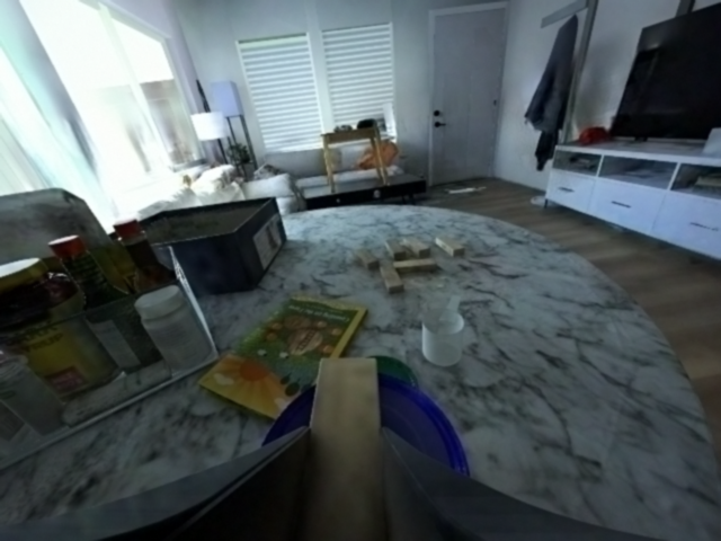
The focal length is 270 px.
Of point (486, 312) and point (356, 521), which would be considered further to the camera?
point (486, 312)

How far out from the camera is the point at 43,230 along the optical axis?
1.082 feet

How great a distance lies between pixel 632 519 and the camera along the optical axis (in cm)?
18.1

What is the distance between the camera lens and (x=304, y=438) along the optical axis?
0.269 ft

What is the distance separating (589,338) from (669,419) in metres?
0.099

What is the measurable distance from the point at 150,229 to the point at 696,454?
3.018ft

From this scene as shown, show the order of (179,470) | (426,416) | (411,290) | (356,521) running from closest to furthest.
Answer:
(356,521), (426,416), (179,470), (411,290)

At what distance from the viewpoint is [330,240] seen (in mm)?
695

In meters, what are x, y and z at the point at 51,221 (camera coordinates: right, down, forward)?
(-0.378, -0.060, 0.332)

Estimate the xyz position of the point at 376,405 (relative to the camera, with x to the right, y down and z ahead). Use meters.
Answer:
(0.006, 0.050, 0.101)

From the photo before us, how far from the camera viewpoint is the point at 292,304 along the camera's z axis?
1.406 feet

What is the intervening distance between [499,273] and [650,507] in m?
0.324

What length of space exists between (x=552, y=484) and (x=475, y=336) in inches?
6.29

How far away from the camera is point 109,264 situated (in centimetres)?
35.3

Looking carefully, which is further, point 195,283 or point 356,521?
point 195,283

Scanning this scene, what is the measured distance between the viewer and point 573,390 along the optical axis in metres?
0.265

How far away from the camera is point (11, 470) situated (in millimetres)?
262
